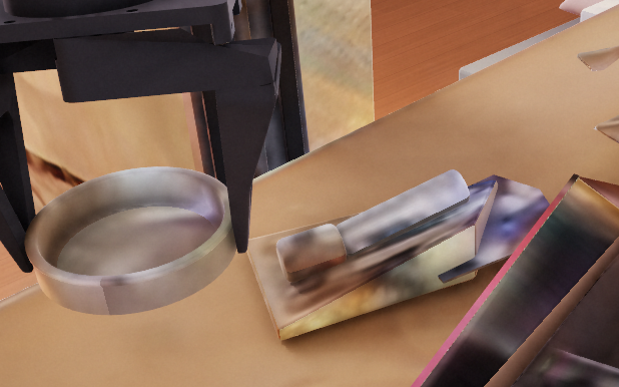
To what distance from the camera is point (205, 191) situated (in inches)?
15.53

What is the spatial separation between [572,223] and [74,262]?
22.5 cm

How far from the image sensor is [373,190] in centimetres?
64.7

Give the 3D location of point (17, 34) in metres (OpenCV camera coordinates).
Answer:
(-0.094, -0.051, 0.310)

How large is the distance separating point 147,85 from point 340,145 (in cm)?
40.1

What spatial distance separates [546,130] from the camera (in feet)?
2.294

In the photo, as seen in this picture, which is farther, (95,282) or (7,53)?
(7,53)

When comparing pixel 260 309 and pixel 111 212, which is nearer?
pixel 111 212

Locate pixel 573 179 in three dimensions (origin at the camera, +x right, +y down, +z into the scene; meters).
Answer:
(0.130, -0.007, 0.464)

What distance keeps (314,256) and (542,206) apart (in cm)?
14.2

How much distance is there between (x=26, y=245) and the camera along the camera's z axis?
0.363m

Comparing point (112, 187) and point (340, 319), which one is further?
point (340, 319)

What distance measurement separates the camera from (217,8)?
0.308 meters

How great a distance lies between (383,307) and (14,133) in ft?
0.781

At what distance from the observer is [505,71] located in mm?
799

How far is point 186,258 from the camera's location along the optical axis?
0.345 m

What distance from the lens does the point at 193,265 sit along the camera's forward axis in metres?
0.348
